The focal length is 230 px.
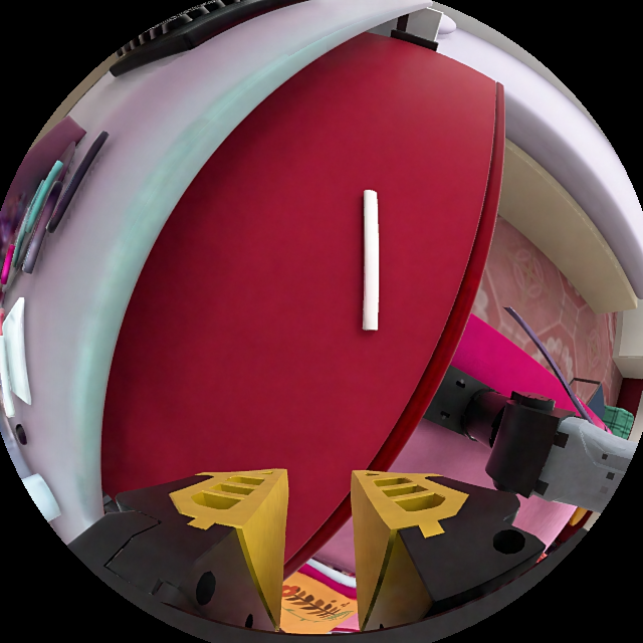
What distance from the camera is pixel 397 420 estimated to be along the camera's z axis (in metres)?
0.11

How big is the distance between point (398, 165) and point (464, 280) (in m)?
0.09

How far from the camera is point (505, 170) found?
0.56 meters

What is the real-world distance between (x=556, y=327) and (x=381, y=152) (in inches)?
50.82

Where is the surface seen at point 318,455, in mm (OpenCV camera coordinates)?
(-1, 74, 114)

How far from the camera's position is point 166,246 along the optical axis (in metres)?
0.13

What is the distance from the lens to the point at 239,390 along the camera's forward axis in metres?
0.12

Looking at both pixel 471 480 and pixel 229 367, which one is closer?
pixel 229 367

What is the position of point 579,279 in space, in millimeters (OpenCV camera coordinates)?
(1364, -221, 677)

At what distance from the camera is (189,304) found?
0.404ft

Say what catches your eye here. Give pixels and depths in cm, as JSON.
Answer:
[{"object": "white stick", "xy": [372, 202], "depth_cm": 11.9}]

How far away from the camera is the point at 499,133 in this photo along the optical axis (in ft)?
0.40

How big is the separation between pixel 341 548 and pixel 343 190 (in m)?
0.43

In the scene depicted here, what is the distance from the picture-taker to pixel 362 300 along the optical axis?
0.12m

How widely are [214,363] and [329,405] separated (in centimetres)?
6.7

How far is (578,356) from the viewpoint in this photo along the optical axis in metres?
0.72

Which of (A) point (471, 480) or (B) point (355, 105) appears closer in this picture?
(B) point (355, 105)

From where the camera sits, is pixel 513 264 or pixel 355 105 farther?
pixel 513 264
